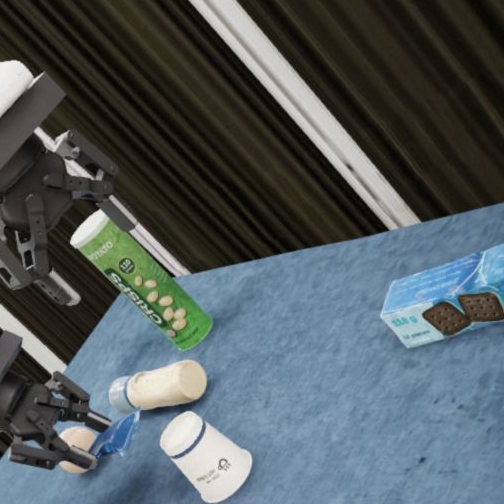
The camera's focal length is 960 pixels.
<question>What's the actual width across the green can at (x=149, y=297)?</question>
<answer>6.7 centimeters</answer>
<question>Does the white paper cup measure less than 4 centimeters from side to side?</question>
<answer>No</answer>
<question>Tell me how long the green can at (x=149, y=297) is, end to end.</question>
<answer>22.4 centimeters</answer>
<question>Estimate the actual length of the white paper cup.</question>
<answer>10.7 centimeters</answer>
<question>What's the 3D distance the blue wrapped snack packet at (x=121, y=432) to the blue cookie box at (x=419, y=318)?</question>
<answer>38.9 centimeters</answer>
<question>For my depth test, please say which of the blue wrapped snack packet and the green can at (x=149, y=297) is the farther object.</question>
<answer>The green can</answer>
